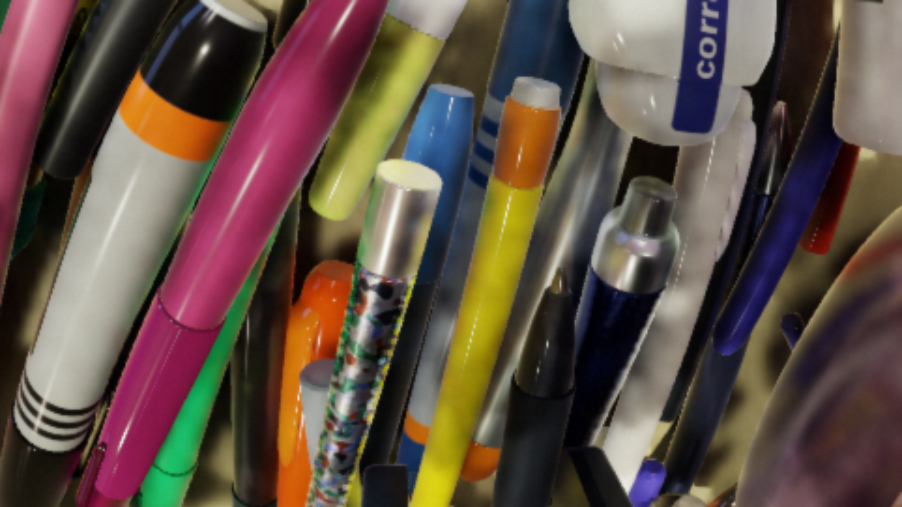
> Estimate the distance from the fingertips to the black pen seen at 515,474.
0.9 cm.
